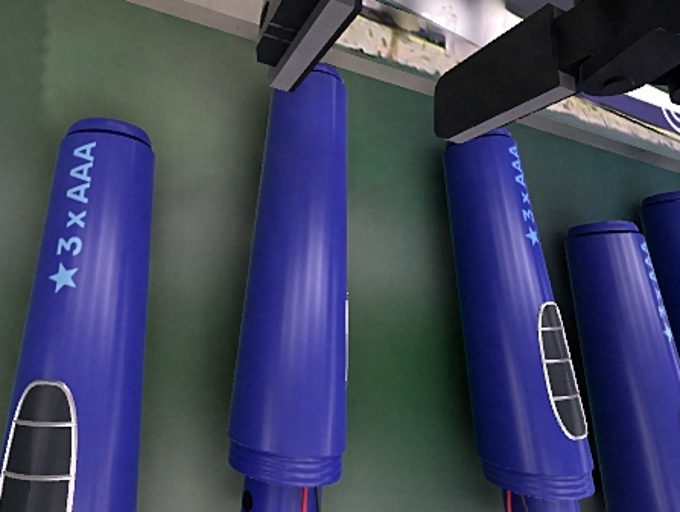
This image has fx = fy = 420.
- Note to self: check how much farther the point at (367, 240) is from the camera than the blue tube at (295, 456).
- Along the optical axis, the point at (367, 240) lies beyond the blue tube at (295, 456) by 6.9 cm.
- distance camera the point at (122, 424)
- The point at (122, 424) is at a depth of 11.4 cm.
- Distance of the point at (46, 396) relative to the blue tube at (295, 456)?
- A straight line from the blue tube at (295, 456) to the point at (46, 396) would be 7.2 cm long.
